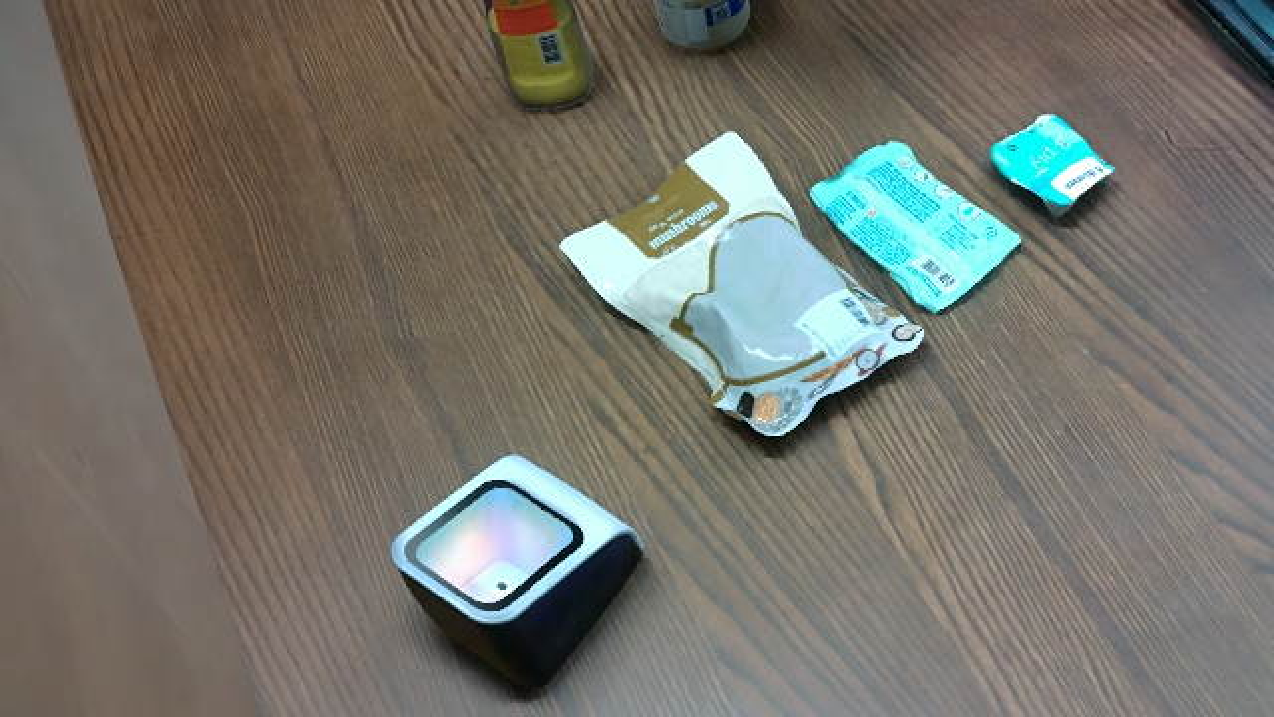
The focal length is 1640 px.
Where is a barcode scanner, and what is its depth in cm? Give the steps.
Position in the image: (518, 546)
Edge pixels: (436, 507), (596, 622)
Span in pixels = √((596 − 436)² + (622 − 507)²) = 197 px
True span ≈ 11.1 cm
Distance = focal length × true span ÷ span in pixels = 1640 × 11.1 ÷ 197 = 92.4 cm
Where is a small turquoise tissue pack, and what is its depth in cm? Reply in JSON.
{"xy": [1050, 162], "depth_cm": 103.5}
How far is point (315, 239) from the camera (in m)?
1.141
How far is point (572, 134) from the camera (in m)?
1.154
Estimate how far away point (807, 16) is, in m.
1.177
